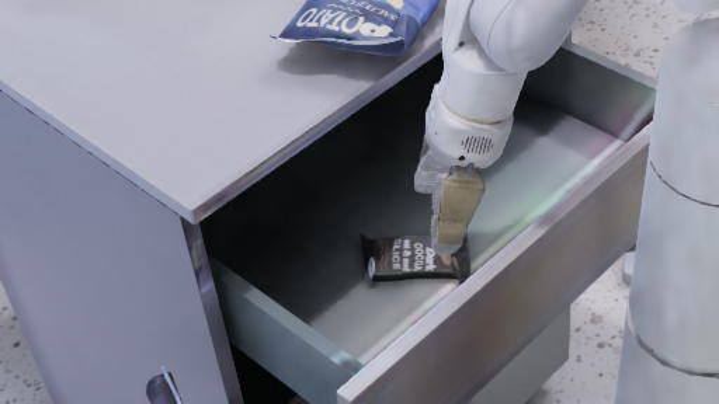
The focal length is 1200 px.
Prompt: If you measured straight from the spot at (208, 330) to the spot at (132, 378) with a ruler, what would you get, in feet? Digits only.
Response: 1.1

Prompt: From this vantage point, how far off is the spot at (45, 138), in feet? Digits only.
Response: 4.2

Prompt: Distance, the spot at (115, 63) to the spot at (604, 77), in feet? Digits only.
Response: 1.9

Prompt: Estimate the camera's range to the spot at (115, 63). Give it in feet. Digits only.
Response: 4.3

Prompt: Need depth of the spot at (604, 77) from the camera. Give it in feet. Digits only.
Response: 4.8

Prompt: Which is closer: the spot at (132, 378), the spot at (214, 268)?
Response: spot at (214, 268)

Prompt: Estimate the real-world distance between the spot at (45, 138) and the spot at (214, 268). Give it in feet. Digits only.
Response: 0.8

